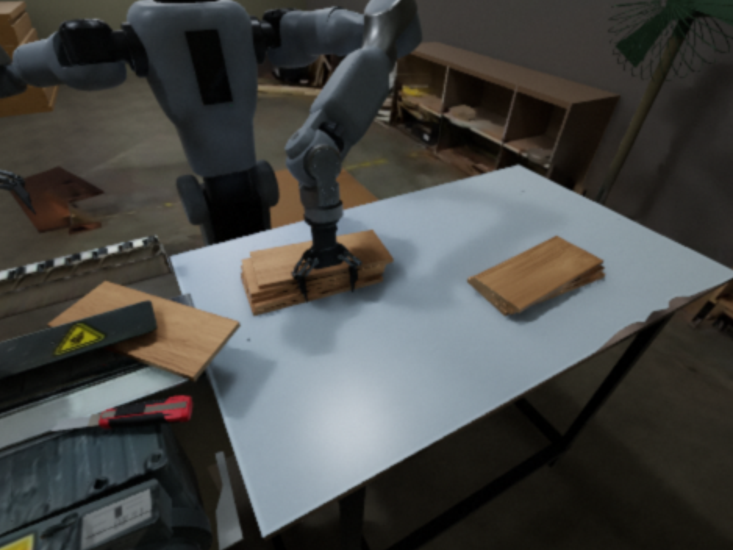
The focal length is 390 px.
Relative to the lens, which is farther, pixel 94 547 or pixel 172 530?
pixel 172 530

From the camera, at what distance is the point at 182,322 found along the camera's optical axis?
65.5cm

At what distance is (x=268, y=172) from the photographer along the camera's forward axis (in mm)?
1154

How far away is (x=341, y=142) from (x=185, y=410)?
1.700 feet

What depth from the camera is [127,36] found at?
2.721 ft

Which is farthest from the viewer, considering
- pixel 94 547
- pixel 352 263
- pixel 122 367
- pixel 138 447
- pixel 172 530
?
pixel 352 263

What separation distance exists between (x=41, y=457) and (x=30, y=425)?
0.179ft

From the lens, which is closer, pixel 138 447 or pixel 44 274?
pixel 138 447

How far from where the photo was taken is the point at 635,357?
1054mm

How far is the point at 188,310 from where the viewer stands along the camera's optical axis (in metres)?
0.679

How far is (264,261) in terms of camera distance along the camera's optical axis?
85.3 centimetres

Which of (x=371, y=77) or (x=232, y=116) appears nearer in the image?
(x=371, y=77)

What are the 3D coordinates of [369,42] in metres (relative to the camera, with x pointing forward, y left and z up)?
(0.768, -0.002, 0.436)

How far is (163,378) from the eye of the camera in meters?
0.594

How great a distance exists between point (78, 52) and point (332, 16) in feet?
1.737

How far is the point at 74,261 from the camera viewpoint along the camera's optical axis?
778 millimetres

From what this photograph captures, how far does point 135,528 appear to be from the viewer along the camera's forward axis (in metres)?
0.432

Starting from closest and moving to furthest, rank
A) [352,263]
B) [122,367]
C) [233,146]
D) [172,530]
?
[172,530]
[122,367]
[352,263]
[233,146]

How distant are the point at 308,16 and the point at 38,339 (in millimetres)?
856

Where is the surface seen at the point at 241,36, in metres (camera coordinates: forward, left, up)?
(0.913, 0.290, 0.540)

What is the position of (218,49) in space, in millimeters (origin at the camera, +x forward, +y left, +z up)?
(887, 335, 500)

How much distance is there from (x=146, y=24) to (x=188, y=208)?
41.8cm

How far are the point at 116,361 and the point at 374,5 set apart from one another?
0.792 meters
